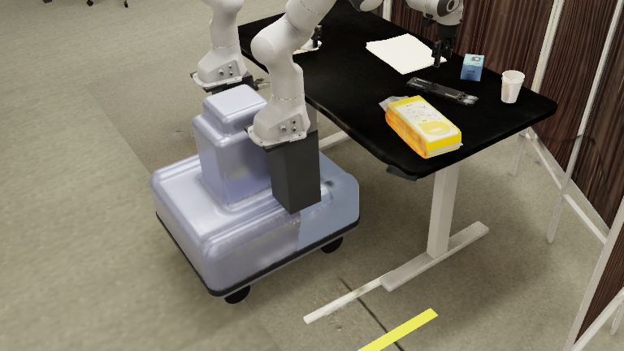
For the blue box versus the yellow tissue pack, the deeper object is the blue box.
